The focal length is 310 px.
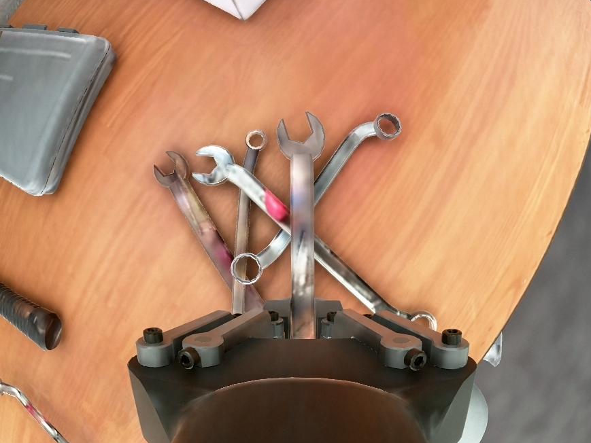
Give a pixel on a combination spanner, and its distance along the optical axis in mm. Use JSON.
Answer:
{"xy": [311, 152], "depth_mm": 173}

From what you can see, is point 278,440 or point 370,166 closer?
point 278,440

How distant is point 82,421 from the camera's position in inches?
8.02

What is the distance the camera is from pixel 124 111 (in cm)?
20.3

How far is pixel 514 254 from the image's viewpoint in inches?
7.80

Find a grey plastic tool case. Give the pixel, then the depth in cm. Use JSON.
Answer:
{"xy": [40, 80], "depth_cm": 16.7}

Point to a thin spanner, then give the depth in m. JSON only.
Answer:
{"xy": [243, 210], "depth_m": 0.192}

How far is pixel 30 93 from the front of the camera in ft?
0.550

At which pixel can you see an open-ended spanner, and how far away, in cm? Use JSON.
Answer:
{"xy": [179, 179], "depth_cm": 19.5}

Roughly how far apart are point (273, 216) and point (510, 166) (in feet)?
0.596

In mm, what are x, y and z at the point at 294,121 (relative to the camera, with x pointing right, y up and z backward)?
(-1, 66, -201)

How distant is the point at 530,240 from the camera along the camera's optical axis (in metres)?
0.198

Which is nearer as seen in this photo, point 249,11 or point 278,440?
point 278,440

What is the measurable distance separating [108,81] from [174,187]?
11.5 cm

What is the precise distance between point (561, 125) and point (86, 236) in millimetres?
405

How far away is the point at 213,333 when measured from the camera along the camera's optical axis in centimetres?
8.1

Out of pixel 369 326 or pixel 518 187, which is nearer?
pixel 369 326

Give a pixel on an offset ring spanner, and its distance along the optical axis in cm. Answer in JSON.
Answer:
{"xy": [328, 170], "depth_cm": 19.5}

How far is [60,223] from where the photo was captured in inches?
8.02

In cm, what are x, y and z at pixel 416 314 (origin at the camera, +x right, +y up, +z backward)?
(8.0, -6.2, -19.2)

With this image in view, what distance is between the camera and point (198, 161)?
0.662 feet

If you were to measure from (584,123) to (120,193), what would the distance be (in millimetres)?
406
